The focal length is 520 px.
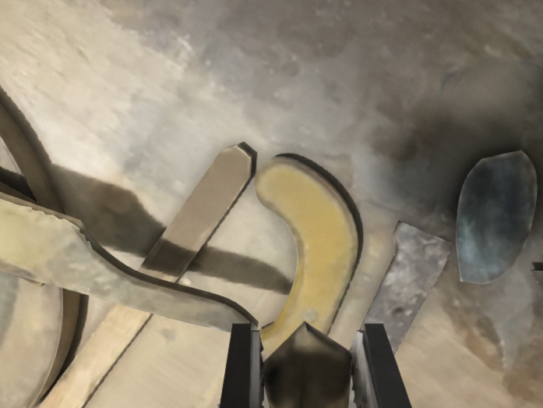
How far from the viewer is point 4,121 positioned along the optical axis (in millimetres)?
364

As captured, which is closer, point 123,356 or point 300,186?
point 300,186

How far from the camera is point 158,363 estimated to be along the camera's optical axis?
411 mm

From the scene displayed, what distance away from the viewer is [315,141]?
1.222 feet

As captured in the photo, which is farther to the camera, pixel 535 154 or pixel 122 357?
pixel 122 357

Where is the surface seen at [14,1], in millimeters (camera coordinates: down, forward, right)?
(-141, 363, -180)

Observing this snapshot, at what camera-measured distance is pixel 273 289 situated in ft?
1.296

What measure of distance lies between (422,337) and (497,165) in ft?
0.456

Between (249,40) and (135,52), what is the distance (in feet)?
0.266

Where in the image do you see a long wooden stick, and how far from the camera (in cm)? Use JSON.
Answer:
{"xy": [174, 261], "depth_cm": 38.0}

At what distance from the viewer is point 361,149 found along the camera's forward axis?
1.221ft

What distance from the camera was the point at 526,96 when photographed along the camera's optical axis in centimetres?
36.1

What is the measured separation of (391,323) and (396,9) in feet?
0.726

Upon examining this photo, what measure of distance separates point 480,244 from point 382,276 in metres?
0.072

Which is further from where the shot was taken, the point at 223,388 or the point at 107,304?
the point at 107,304

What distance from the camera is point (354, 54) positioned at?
0.360m

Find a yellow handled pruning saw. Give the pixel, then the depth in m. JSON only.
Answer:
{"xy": [319, 262], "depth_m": 0.369}

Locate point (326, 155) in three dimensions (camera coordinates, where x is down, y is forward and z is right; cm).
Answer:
(-3.4, 37.4, 3.9)

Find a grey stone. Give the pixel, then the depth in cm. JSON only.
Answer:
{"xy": [495, 215], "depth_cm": 35.6}

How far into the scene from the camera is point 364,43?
1.176 feet
